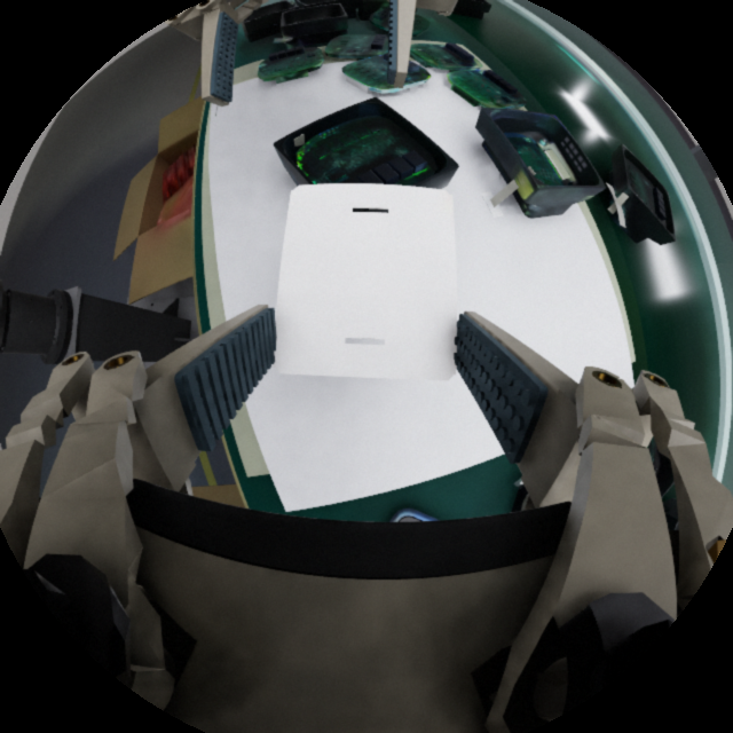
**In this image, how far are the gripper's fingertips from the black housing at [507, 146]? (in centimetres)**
18.5 cm.

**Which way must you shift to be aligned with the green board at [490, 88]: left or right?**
Right.

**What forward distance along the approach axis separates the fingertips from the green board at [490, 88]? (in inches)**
7.6 in.

